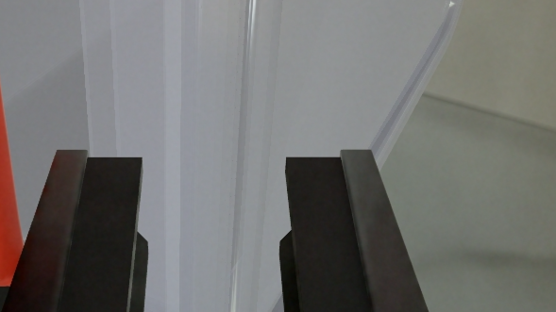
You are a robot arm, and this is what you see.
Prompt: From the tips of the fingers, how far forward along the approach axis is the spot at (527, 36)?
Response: 29.2 centimeters

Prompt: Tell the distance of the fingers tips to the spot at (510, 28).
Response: 37.1 centimeters

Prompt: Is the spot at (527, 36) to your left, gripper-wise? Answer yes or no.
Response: no

